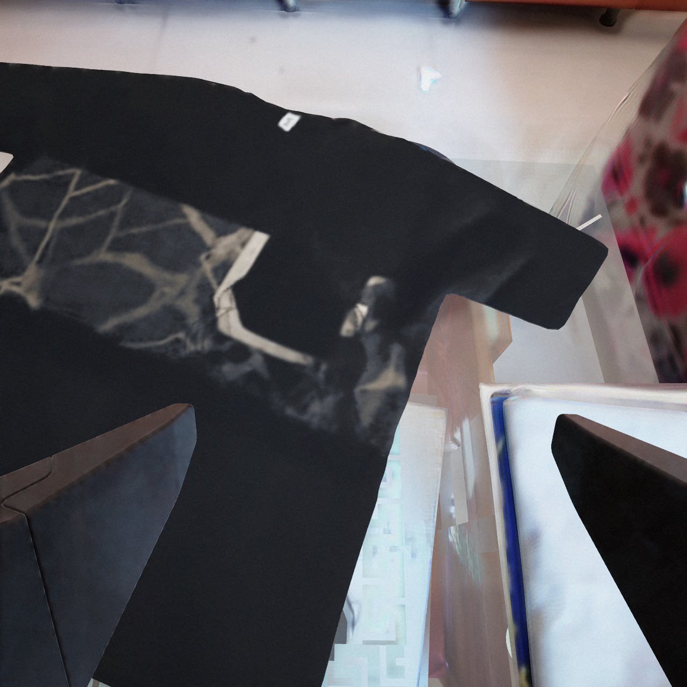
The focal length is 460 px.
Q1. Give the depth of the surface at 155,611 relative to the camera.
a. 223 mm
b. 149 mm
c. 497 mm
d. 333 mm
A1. d. 333 mm

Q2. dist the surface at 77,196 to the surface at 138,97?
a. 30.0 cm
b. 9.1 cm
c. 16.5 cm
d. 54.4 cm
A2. c. 16.5 cm

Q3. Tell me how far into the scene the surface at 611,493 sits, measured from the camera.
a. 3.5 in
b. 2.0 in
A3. a. 3.5 in

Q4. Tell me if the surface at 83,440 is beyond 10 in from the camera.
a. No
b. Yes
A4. b. Yes

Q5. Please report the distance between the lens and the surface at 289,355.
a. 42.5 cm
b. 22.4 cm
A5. a. 42.5 cm

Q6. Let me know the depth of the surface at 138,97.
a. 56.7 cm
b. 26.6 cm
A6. a. 56.7 cm

